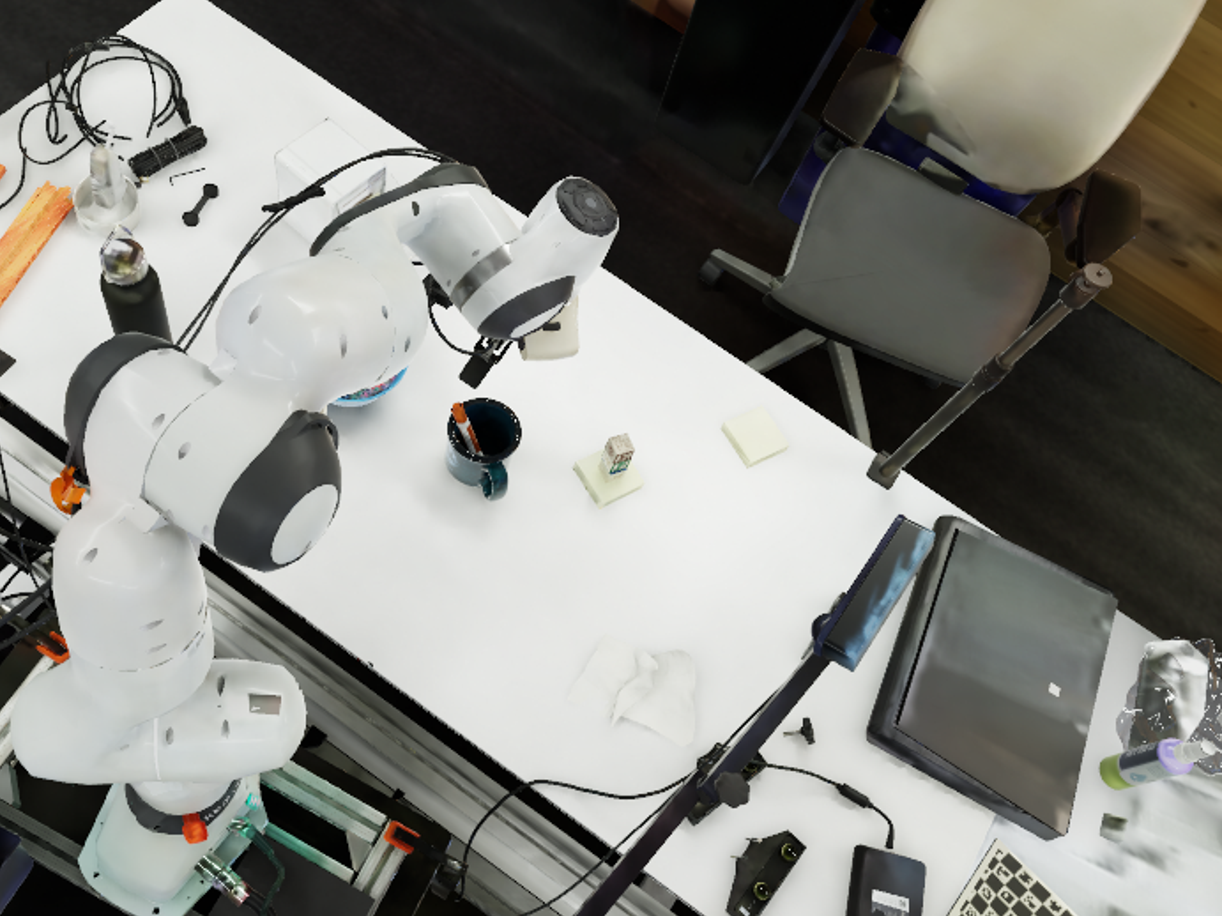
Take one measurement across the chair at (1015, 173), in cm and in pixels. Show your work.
True size ~ 63.3 cm
Endpoints: (853, 56), (1120, 249)
Size in the image = sqrt((1120 - 853)**2 + (249 - 56)**2) = 329 px
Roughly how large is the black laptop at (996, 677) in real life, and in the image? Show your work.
True size ~ 30.7 cm
Endpoints: (894, 643), (1092, 709)
Size in the image = sqrt((1092 - 894)**2 + (709 - 643)**2) = 209 px
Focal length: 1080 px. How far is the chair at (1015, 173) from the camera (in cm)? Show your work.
Depth = focal length * true size / size in the image = 1080 * 63.3 / 329 = 207.8 cm
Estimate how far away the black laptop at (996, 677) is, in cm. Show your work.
Depth = focal length * true size / size in the image = 1080 * 30.7 / 209 = 158.6 cm
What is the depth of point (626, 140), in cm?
294.4
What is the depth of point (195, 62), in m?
1.802
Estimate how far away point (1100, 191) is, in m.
2.081
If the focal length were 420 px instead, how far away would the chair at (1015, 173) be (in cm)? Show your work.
Depth = focal length * true size / size in the image = 420 * 63.3 / 329 = 80.8 cm
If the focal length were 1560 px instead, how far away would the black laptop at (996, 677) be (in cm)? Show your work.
Depth = focal length * true size / size in the image = 1560 * 30.7 / 209 = 229.1 cm
